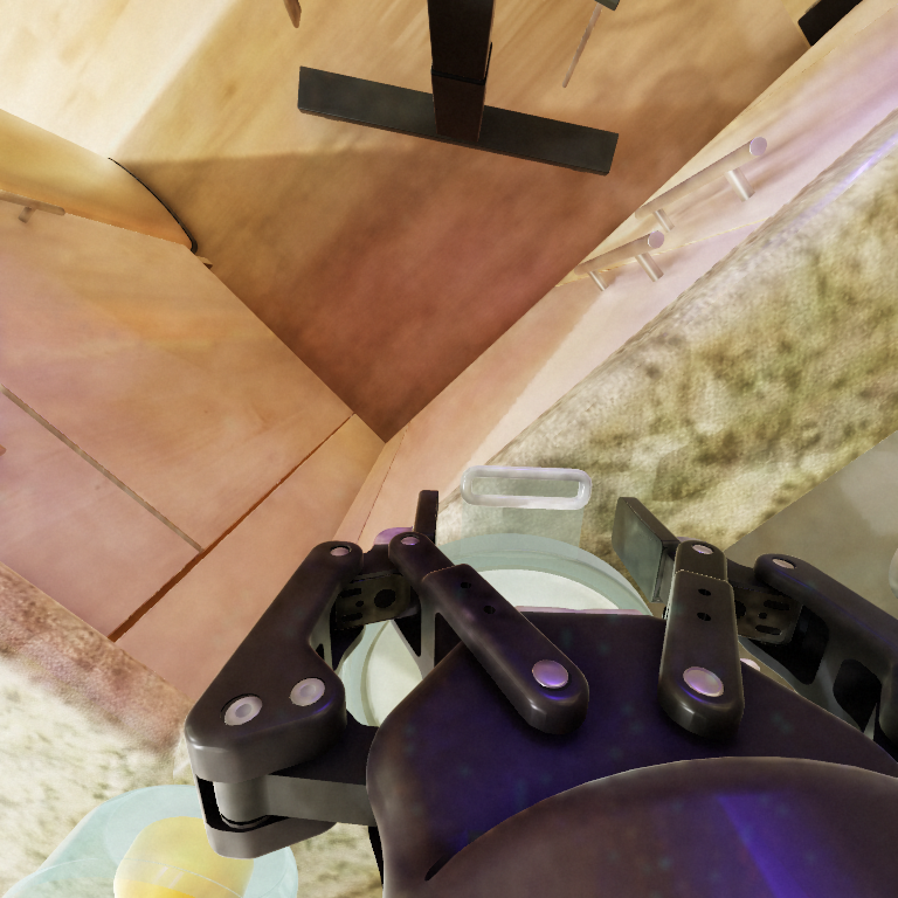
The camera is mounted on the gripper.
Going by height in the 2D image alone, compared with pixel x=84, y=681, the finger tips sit higher.
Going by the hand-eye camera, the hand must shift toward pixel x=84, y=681 down.
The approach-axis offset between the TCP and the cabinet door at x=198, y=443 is 287 mm.
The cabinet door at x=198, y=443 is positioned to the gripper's left.
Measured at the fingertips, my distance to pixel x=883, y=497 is 369 mm.
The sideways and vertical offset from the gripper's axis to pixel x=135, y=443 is 329 mm left and 40 mm down.
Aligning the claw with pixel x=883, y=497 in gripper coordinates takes 323 mm right and 67 mm down.
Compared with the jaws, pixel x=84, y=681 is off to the left.
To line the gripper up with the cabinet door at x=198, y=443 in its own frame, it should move 311 mm left and 59 mm down.
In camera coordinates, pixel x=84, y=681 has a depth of 225 mm.
